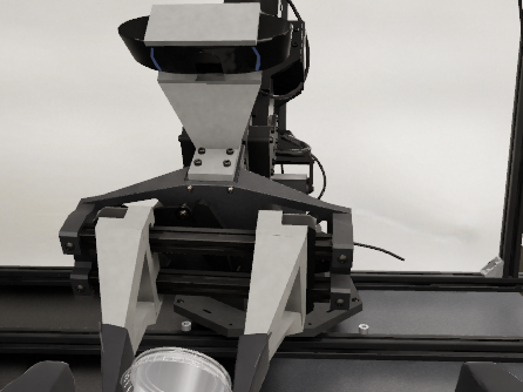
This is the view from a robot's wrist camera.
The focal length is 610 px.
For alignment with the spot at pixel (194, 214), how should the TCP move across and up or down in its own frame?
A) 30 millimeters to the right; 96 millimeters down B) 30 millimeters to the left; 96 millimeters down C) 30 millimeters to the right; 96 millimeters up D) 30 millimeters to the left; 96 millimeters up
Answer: B)
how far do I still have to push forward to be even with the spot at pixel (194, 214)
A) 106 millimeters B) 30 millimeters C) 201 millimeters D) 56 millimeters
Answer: C)
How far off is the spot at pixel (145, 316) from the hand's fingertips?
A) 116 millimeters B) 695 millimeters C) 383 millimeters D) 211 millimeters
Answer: D)
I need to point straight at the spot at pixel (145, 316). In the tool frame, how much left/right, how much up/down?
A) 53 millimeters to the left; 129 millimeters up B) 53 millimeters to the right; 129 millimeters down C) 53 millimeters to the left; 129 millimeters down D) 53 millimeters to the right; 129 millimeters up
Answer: C)
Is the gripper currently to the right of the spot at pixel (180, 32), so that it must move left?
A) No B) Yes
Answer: B)
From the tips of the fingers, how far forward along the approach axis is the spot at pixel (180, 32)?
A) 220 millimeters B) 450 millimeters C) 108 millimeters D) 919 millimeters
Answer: A)
